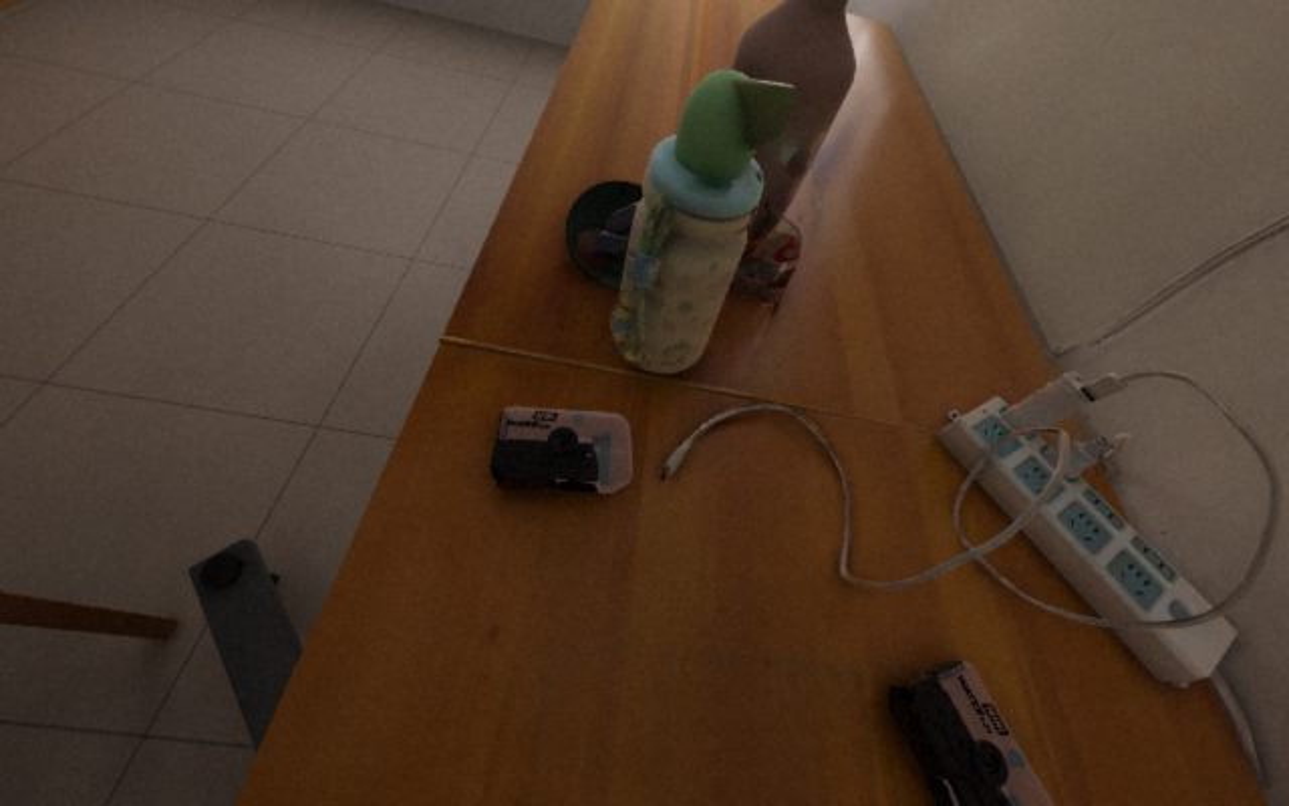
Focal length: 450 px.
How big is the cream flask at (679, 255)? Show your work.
True size ≈ 20.1 cm
Endpoints: (642, 368), (740, 72)
Size in pixels = √((740 - 642)² + (368 - 72)²) = 312 px
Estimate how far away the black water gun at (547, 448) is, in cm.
30.4
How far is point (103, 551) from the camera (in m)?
0.88
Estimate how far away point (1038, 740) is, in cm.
28.6
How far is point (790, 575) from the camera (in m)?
0.32
